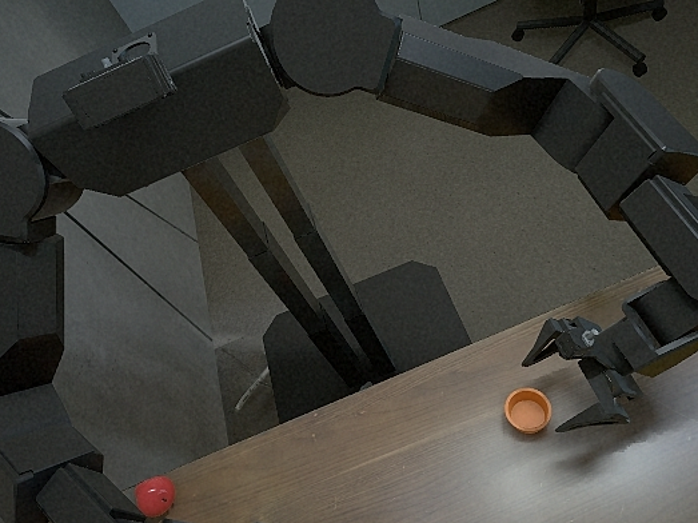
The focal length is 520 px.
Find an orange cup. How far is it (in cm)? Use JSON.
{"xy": [537, 412], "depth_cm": 73.7}
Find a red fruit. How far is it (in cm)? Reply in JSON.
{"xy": [154, 491], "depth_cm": 78.1}
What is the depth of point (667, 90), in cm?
208.1
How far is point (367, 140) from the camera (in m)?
2.403
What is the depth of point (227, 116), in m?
0.583
